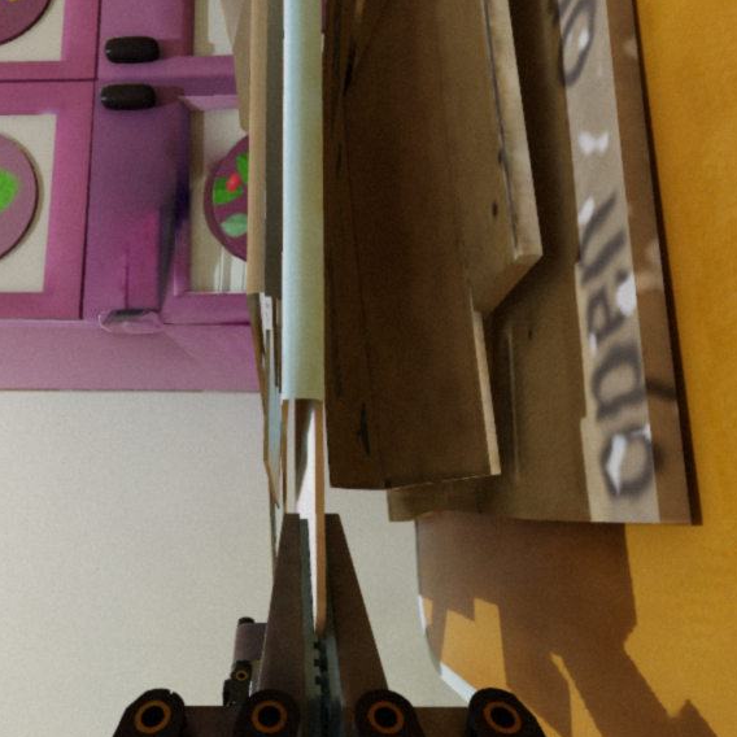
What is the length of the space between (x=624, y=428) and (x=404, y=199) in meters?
0.13

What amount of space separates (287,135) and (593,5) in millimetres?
74

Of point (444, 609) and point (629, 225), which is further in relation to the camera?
point (444, 609)

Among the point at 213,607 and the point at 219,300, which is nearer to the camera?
the point at 219,300

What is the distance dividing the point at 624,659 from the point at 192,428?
3.938 feet

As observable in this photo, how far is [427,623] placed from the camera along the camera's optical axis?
0.31 meters

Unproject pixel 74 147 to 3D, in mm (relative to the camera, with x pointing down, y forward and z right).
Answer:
(-342, 801, -462)

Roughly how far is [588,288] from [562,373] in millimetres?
22

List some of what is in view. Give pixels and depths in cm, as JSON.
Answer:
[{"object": "flattened light blue shoe box", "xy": [299, 100], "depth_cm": 13.5}, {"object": "flattened carton", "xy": [414, 375], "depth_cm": 20.5}]

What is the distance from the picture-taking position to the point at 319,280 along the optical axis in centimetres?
12.6

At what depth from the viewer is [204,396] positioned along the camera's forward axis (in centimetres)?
125.2

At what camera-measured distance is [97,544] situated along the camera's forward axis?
1.10 m

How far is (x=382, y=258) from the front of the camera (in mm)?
234

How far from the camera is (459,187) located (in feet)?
0.57

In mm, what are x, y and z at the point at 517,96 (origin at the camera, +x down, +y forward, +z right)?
(-66, 145, 35)

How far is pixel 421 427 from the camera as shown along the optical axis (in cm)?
20.1

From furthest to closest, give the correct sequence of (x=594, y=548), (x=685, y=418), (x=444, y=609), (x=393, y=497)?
(x=393, y=497)
(x=444, y=609)
(x=594, y=548)
(x=685, y=418)

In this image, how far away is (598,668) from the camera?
0.14m
